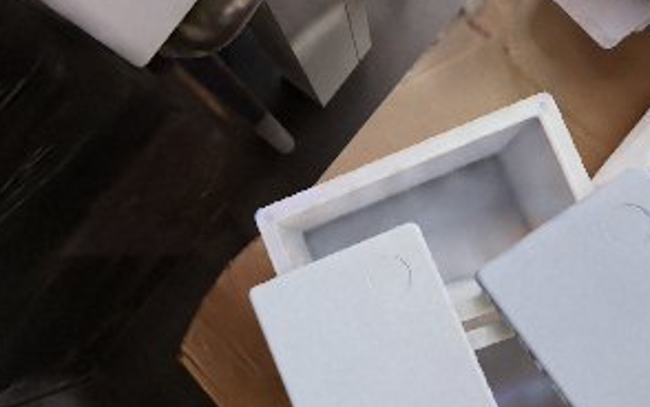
The photo places the surface at (511, 332) at a depth of 43.6 cm.
The estimated distance from the surface at (511, 332) to the white foam lid @ (580, 282) is 6.3 cm.
The camera depth at the white foam lid @ (580, 282) is 41.5 cm.
When the surface at (184, 12) and the surface at (63, 9) are compared by camera distance, the farther is the surface at (184, 12).
